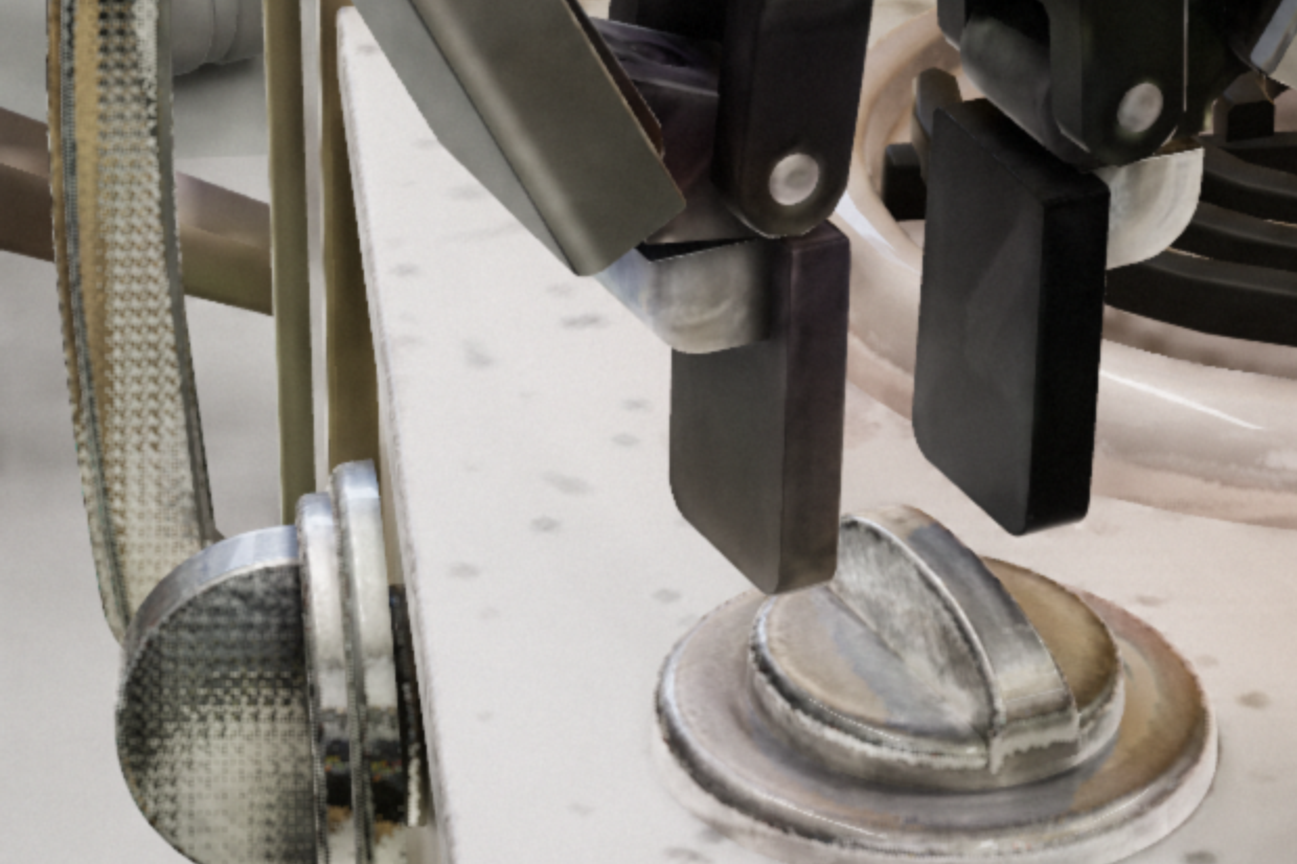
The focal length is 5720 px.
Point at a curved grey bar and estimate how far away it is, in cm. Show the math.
Pixel: (114, 432)
Edge pixels: (56, 263), (181, 254)
Span in pixels = √((181 − 56)² + (263 − 254)²) = 125 px
True span ≈ 1.7 cm
Depth = focal length × true span / span in pixels = 5720 × 1.7 / 125 = 77.8 cm
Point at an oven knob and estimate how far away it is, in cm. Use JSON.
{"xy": [245, 645], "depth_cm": 64.2}
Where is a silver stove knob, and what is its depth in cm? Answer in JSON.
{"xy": [858, 672], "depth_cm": 53.6}
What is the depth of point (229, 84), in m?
2.047
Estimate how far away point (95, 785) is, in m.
1.623
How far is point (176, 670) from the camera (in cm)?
64.2
